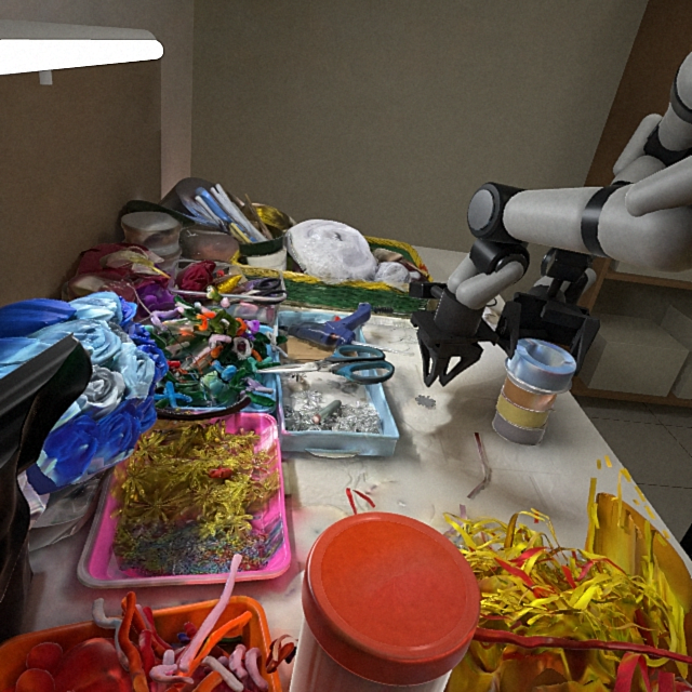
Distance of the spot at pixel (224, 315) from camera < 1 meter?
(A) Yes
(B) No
(A)
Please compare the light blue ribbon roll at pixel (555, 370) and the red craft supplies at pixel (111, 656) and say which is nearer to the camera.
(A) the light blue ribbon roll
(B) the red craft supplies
(B)
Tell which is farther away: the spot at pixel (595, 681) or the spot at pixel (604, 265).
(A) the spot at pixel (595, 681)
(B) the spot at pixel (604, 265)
(B)
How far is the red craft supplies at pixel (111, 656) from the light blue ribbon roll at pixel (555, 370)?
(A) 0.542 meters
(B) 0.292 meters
(A)
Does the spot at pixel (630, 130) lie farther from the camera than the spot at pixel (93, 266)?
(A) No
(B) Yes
(B)
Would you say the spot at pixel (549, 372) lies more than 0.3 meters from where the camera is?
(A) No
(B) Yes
(B)
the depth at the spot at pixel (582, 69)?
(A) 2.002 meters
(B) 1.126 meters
(A)
